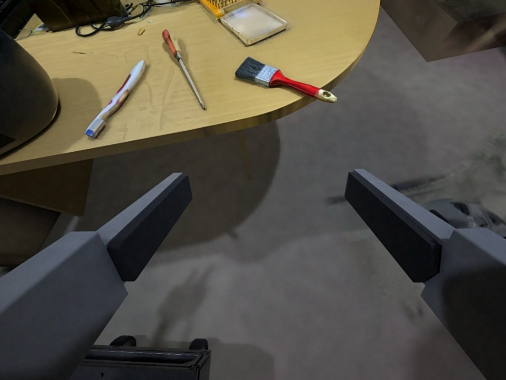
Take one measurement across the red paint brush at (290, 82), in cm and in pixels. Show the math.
Physical size ≈ 18.3 cm
Edges: (240, 65), (336, 98)
Size in pixels = √((336 - 240)² + (98 - 65)²) = 102 px
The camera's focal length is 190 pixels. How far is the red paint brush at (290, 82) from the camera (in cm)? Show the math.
Distance = focal length · physical size / size in pixels = 190 · 18.3 / 102 = 34.1 cm
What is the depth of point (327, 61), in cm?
35.4
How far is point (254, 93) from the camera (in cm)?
33.3
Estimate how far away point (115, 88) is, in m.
0.365
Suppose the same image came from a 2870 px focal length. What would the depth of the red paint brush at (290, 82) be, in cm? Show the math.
Distance = focal length · physical size / size in pixels = 2870 · 18.3 / 102 = 514.9 cm
